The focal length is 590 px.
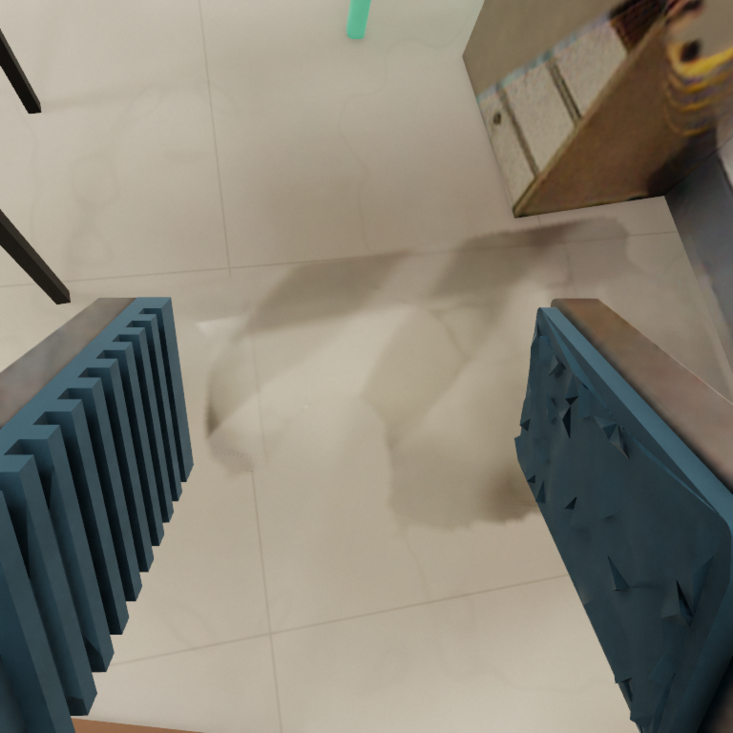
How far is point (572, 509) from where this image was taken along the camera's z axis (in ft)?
0.199

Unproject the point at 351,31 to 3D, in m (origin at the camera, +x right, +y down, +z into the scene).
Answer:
(-0.030, -0.669, 1.187)

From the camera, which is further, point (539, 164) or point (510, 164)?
point (510, 164)

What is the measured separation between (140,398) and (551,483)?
0.045 meters

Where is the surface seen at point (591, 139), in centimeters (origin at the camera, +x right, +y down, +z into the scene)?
(35.3, -35.6, 93.4)

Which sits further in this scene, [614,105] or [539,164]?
[539,164]

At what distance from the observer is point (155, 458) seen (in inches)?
2.63

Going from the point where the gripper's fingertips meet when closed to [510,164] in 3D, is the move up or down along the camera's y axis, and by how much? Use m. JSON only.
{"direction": "up", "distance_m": 0.387}

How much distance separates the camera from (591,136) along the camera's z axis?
36.45 inches

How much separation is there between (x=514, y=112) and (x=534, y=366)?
44.76 inches

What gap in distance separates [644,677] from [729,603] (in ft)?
0.042

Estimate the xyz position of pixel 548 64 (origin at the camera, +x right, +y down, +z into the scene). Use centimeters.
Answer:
(29.2, -48.5, 95.6)

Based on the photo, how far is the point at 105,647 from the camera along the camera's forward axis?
0.171ft

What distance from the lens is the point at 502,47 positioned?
1080 mm

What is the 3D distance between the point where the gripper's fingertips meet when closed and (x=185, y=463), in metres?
0.024

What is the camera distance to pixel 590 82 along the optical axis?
2.841 feet

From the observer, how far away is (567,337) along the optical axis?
0.063 meters

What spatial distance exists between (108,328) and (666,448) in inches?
2.09

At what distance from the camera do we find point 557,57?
3.047ft

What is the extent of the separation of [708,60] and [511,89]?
351 mm

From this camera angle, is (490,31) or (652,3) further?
(490,31)

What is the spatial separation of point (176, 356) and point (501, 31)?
3.930ft

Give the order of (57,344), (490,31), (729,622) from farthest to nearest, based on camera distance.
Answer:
(490,31), (57,344), (729,622)

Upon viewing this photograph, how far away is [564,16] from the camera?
2.934 feet

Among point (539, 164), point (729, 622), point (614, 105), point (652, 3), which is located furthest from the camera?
point (539, 164)

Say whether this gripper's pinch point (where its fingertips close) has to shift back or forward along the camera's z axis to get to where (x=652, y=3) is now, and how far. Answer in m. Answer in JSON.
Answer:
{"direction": "forward", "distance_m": 0.651}

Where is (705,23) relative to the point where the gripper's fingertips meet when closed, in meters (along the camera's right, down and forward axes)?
(0.417, -0.422, 0.651)
